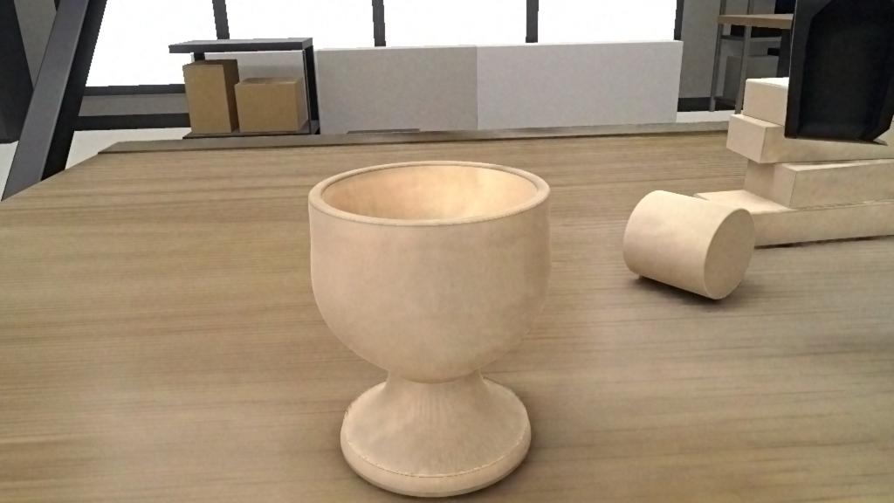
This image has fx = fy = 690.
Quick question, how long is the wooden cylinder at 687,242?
I'd put the wooden cylinder at 687,242 at 4cm.
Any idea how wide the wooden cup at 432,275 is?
Approximately 4cm.
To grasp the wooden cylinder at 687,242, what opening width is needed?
It's about 3cm across.
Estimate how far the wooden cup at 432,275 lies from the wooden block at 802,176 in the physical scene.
Around 20cm.
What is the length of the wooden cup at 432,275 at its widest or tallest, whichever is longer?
It's about 7cm long.
